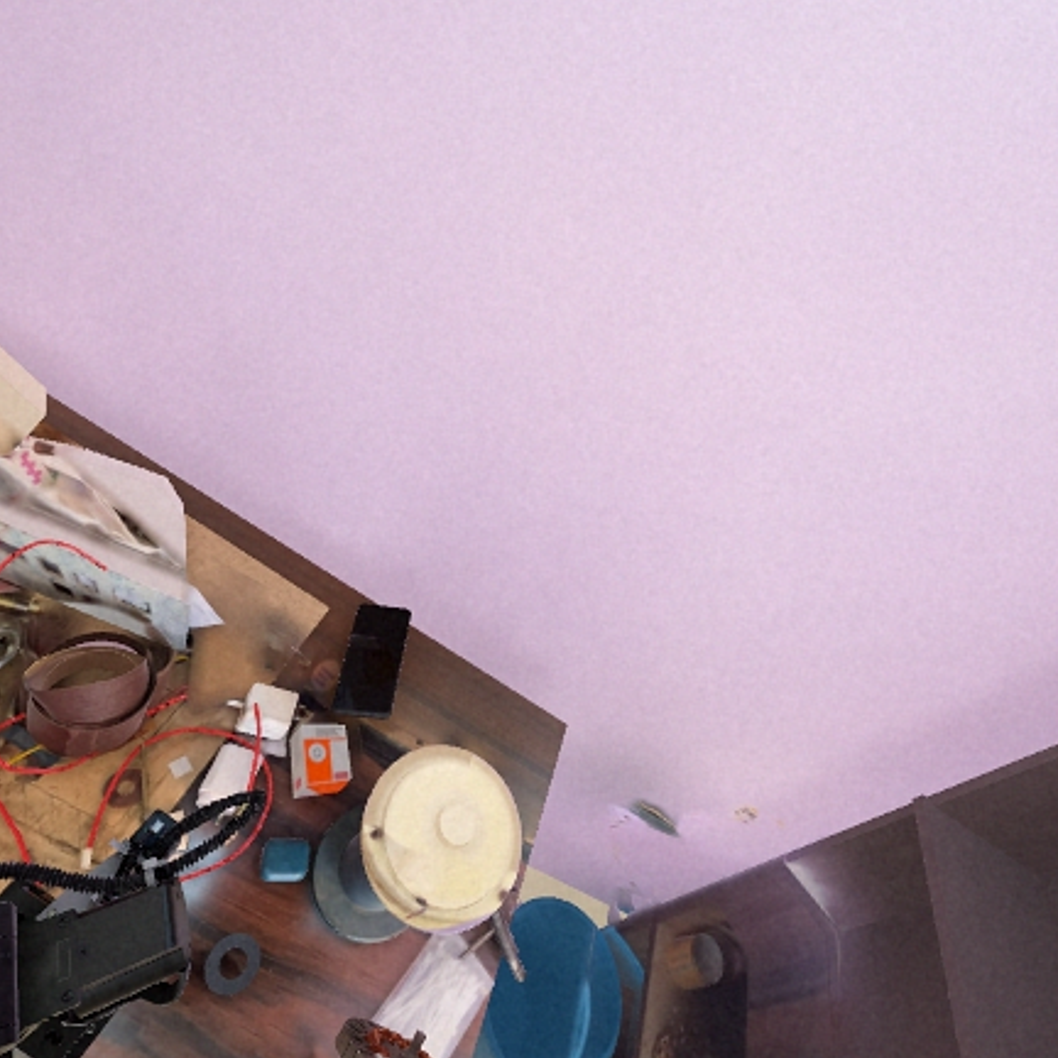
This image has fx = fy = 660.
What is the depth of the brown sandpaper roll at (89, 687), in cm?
68.7
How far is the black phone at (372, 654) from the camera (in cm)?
93.5
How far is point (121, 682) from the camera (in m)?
0.682
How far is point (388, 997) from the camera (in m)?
0.726
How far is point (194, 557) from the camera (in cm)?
92.3
